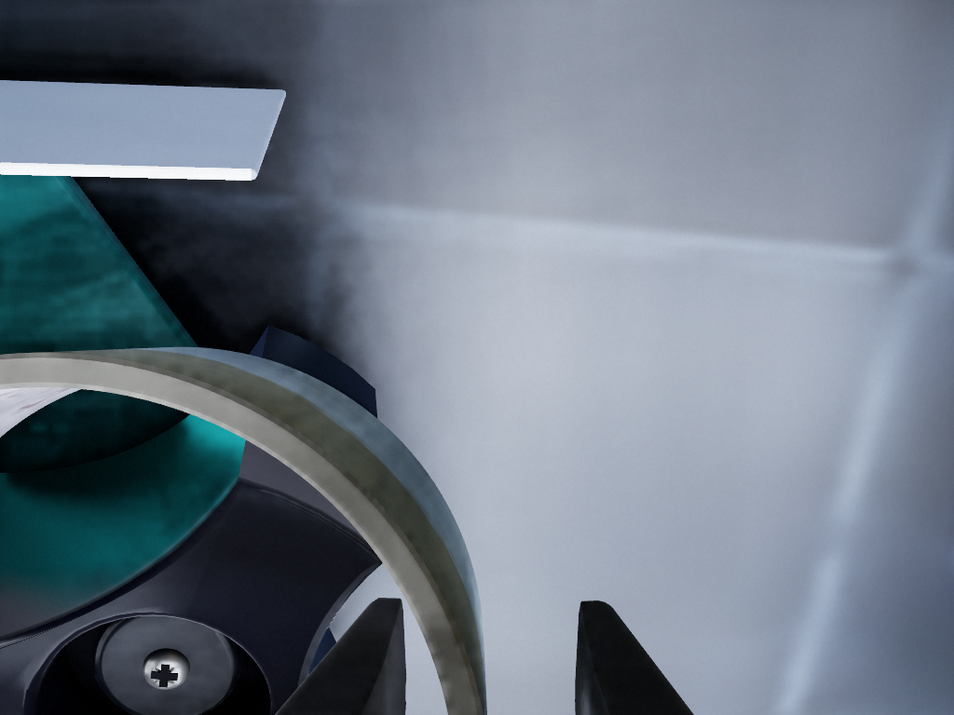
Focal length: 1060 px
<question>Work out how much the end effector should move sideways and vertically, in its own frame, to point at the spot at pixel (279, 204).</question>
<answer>35 mm to the left / 26 mm up</answer>
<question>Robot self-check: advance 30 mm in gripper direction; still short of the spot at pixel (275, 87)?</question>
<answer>yes</answer>
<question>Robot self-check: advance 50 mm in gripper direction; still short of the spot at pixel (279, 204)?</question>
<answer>yes</answer>
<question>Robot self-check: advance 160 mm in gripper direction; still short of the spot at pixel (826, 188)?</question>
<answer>no</answer>
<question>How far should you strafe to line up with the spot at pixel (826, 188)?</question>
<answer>55 mm to the right</answer>
